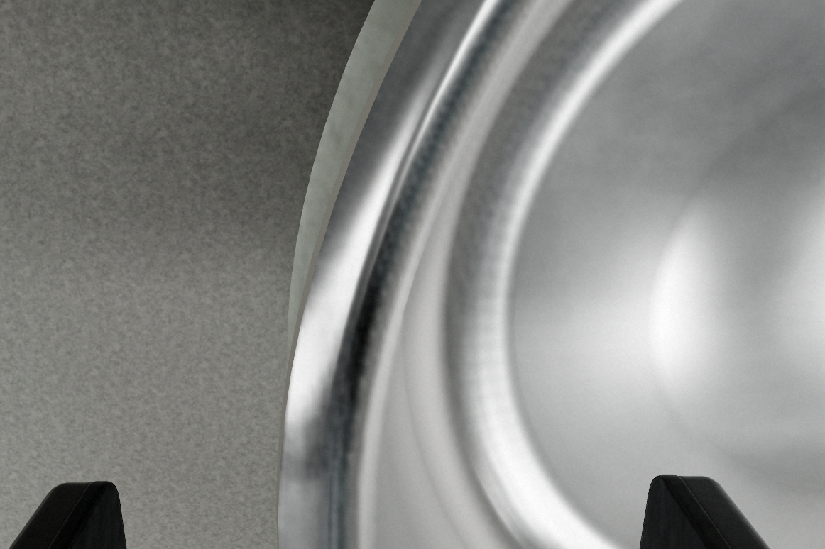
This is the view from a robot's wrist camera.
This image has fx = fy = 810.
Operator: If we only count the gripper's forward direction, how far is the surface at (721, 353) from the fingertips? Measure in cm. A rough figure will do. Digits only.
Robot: 9
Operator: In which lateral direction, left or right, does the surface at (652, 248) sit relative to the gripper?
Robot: right
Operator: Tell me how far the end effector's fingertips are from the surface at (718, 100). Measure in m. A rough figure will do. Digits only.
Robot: 0.13
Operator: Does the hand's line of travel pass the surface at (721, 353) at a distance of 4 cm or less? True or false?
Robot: false
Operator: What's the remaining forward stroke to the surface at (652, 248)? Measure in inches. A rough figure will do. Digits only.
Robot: 4
